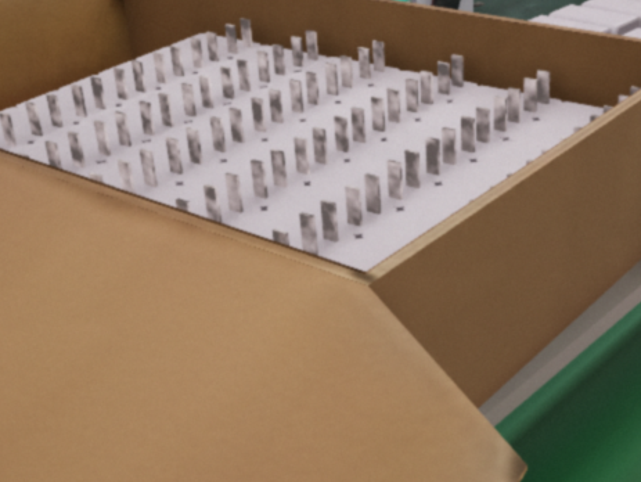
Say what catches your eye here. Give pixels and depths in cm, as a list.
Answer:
- white charger (151, 71): 63.7 cm

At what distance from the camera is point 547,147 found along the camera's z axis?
504 mm

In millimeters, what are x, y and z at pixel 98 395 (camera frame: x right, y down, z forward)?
(-65, 45, 334)

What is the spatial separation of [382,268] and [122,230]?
0.097 metres

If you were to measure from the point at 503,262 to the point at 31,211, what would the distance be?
17.0cm

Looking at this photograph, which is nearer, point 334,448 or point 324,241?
point 334,448

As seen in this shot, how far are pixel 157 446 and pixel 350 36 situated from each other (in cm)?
37.2

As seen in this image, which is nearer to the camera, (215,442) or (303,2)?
(215,442)

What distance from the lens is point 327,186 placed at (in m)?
0.484

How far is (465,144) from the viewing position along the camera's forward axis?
0.505 meters

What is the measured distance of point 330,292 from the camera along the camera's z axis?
34.2 cm

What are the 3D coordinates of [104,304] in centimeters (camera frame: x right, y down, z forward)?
(-6.8, 2.0, 36.5)

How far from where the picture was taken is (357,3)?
0.628 metres

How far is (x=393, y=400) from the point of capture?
11.95 inches

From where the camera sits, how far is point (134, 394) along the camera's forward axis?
33.0cm

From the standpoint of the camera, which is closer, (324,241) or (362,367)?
(362,367)

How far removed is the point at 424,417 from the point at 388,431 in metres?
0.010

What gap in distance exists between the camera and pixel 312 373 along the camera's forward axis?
319 millimetres
